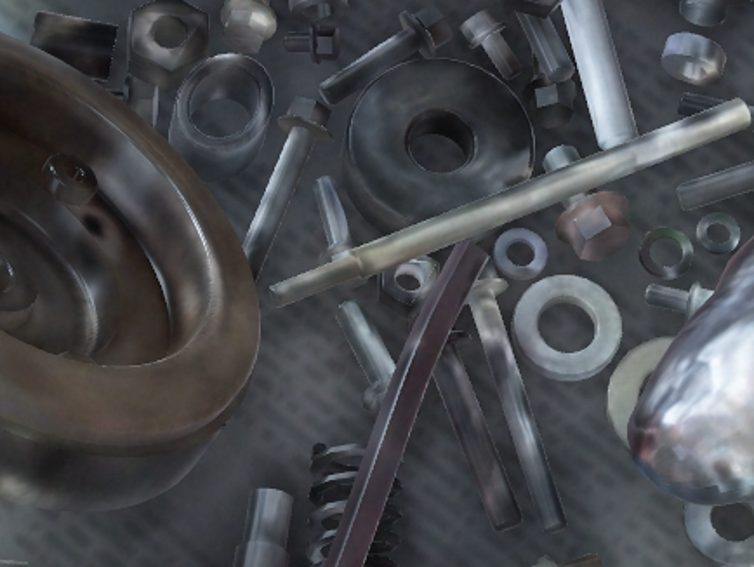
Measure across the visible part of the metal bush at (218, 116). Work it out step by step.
Physical size ≈ 2.0 cm
Endpoints: (174, 105), (267, 129)
Apparent size = √((267 - 174)² + (129 - 105)²) = 96 px
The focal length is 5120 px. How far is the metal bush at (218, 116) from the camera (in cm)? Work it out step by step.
Depth = focal length × physical size / apparent size = 5120 × 2.0 / 96 = 106.7 cm
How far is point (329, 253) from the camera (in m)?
1.050
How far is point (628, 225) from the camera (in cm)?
105.5
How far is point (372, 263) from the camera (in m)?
1.040
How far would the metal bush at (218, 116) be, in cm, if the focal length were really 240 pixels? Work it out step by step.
Depth = focal length × physical size / apparent size = 240 × 2.0 / 96 = 5.0 cm
